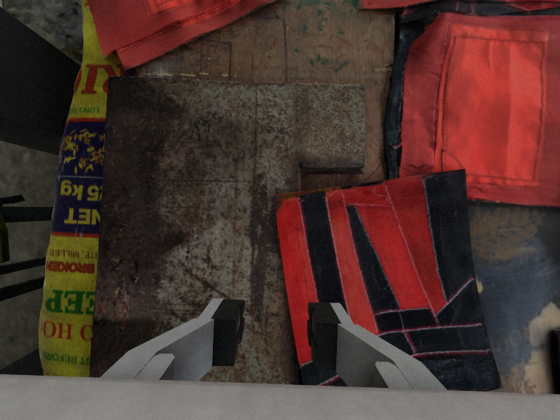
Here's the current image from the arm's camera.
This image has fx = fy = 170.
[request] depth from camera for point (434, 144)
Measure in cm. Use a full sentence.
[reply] Relative to the camera, point (434, 144) sits at a depth of 19.4 cm.
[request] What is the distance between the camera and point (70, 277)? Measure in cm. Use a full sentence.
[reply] Point (70, 277) has a depth from the camera of 21.1 cm.
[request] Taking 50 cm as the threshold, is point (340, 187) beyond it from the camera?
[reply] no
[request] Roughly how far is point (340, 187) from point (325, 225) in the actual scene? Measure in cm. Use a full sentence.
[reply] The 3D distance between point (340, 187) and point (325, 225) comes to 4.6 cm.
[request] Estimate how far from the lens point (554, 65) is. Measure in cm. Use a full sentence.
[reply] The estimated depth of point (554, 65) from the camera is 19.1 cm.
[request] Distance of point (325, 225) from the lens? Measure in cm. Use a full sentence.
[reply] From the lens, point (325, 225) is about 18.6 cm away.
